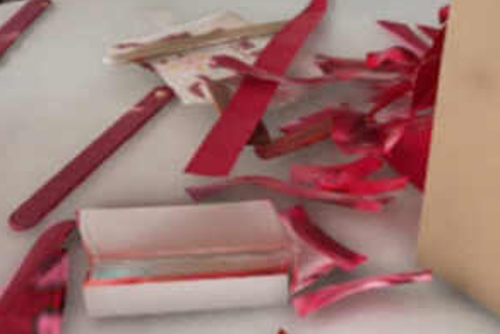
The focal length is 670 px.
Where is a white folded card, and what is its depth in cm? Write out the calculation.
Position in the image: (170, 238)
Opposite edges: (89, 263), (316, 248)
Apparent size = √((316 − 89)² + (263 − 248)²) = 227 px
Physical size ≈ 9.3 cm
Distance from the camera = focal length × physical size ÷ apparent size = 670 × 9.3 ÷ 227 = 27.4 cm
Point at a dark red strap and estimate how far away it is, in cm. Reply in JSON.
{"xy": [115, 134], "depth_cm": 35.6}
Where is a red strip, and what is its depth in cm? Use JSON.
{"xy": [214, 146], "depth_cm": 31.3}
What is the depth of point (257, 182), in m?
0.325
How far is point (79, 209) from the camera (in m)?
0.305
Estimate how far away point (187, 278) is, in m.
0.265
